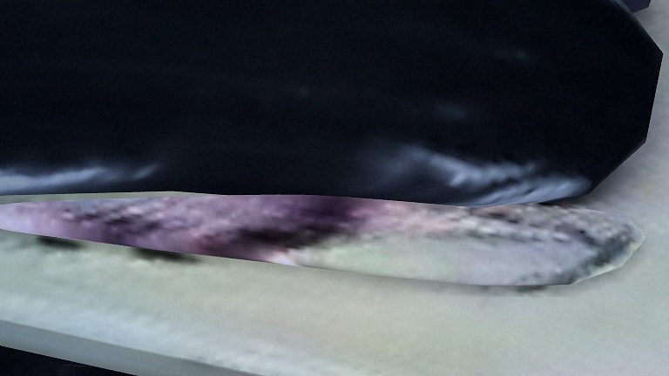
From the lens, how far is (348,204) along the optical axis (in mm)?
1456

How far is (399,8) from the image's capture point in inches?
56.20

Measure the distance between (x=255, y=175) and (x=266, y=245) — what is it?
0.136ft

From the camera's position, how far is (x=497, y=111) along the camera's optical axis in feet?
4.627

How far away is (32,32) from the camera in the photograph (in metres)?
1.423

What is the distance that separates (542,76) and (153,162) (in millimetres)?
229

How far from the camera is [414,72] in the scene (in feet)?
4.628

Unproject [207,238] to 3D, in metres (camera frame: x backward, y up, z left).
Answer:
(-1.448, -0.030, 0.074)

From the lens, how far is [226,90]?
1.406 m

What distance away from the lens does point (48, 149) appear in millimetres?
1433

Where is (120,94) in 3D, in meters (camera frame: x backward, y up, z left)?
(-1.411, 0.053, 0.121)

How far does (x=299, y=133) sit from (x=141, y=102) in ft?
0.298

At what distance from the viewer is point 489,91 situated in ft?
4.633

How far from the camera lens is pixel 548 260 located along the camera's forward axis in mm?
1432

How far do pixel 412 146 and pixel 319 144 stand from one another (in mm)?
53

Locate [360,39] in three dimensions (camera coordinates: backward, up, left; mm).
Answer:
(-1417, 84, -15)

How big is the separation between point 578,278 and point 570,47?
5.23 inches

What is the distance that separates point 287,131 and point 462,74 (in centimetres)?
10.4
